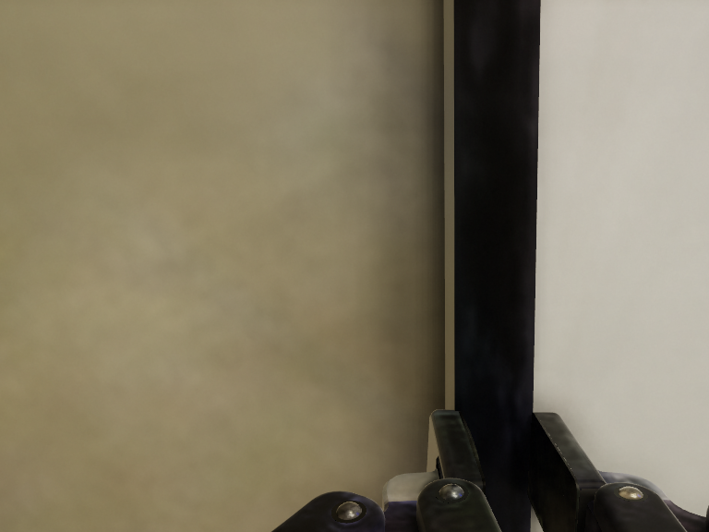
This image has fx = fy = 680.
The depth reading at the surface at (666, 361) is 162 mm.
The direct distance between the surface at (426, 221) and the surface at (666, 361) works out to 69 mm.
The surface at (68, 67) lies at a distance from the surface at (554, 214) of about 125 mm.
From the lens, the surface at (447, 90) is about 158 mm away.
